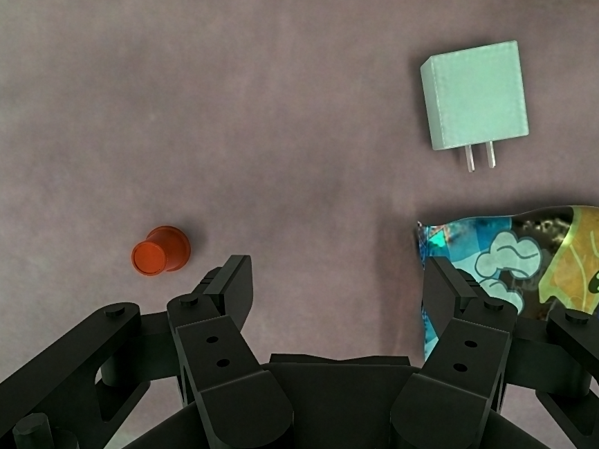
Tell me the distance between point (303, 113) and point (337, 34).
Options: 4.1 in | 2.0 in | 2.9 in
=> 2.0 in
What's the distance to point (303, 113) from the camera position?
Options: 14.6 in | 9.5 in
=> 9.5 in
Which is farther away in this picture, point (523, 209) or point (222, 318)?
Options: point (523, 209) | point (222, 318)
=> point (523, 209)
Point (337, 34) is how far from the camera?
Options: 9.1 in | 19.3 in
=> 9.1 in
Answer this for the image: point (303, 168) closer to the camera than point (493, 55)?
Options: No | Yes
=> No
